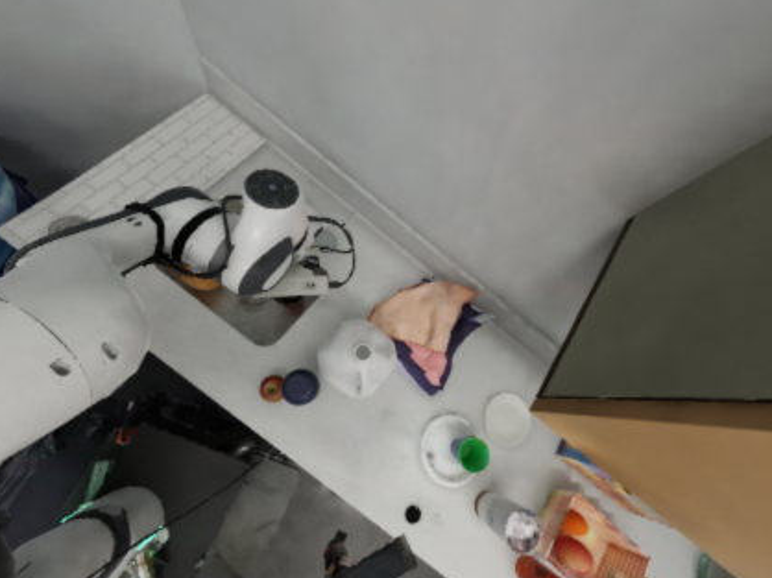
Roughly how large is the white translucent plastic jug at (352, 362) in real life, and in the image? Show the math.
Real span ~ 16.2 cm
Opposite edges: (333, 387), (380, 328)
Apparent span = sqrt((380 - 333)**2 + (387 - 328)**2) = 75 px
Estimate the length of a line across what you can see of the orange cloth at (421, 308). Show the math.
Real span ~ 17.1 cm
Opposite edges: (411, 341), (430, 282)
Apparent span = sqrt((430 - 411)**2 + (341 - 282)**2) = 62 px
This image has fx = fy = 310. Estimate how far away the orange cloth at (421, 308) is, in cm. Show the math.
Depth = focal length * real span / apparent span = 310 * 17.1 / 62 = 85.5 cm
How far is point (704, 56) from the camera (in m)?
0.305
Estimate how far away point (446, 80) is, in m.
0.475
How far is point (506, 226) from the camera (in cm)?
62.6
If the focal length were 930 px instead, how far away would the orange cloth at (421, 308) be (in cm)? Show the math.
Depth = focal length * real span / apparent span = 930 * 17.1 / 62 = 256.5 cm
